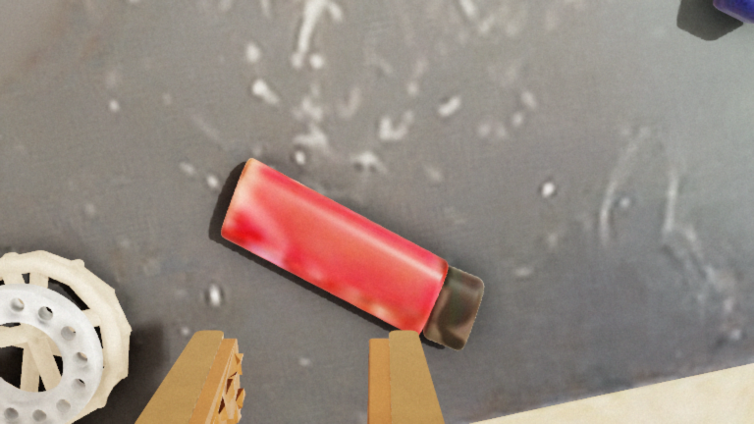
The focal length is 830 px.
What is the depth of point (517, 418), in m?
0.26
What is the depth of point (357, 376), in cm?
25.6
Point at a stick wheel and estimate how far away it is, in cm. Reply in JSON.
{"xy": [56, 270], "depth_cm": 23.7}
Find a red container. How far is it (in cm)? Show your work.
Location: (369, 257)
Opposite edges: (233, 195), (473, 320)
Span in the image = √((473 − 233)² + (320 − 195)²) = 271 px
Real span ≈ 7.7 cm
Distance from the camera = focal length × real span ÷ span in the image = 830 × 7.7 ÷ 271 = 23.6 cm
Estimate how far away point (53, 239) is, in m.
0.25
